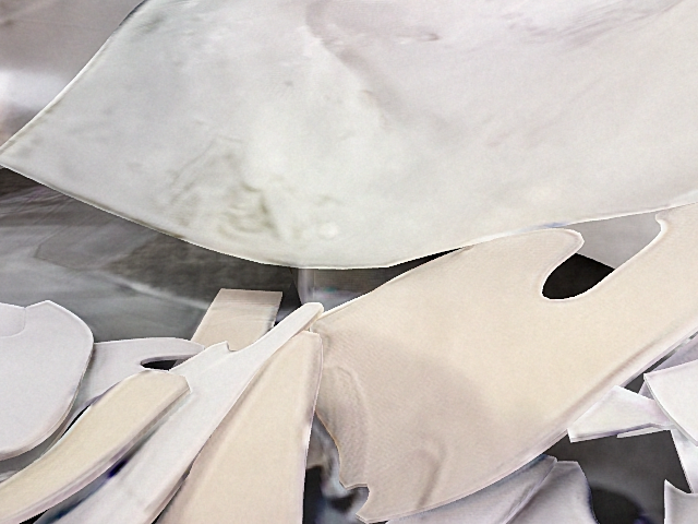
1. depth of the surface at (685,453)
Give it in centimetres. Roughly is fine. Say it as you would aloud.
eighteen centimetres
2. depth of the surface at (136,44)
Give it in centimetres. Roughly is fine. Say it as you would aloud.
twenty-seven centimetres
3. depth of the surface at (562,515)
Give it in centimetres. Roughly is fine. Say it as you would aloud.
seventeen centimetres
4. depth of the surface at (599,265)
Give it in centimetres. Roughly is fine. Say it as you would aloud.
twenty-eight centimetres
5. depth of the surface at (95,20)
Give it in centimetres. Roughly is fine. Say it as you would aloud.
thirty-six centimetres
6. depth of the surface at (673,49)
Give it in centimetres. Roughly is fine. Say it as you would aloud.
twenty-two centimetres
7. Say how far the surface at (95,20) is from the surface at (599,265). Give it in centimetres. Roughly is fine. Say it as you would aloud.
twenty-four centimetres
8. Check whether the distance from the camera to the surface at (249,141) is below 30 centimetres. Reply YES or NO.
YES
